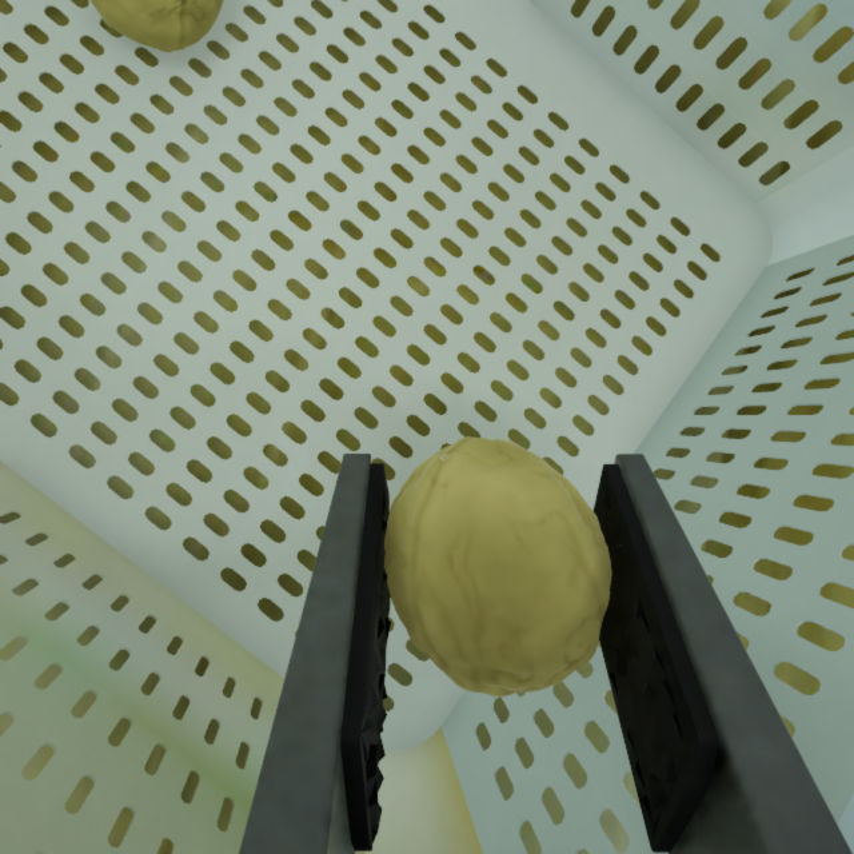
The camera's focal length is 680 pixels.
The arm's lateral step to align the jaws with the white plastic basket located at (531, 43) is 2.2 centimetres right.
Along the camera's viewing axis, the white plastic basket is 20.5 centimetres out.
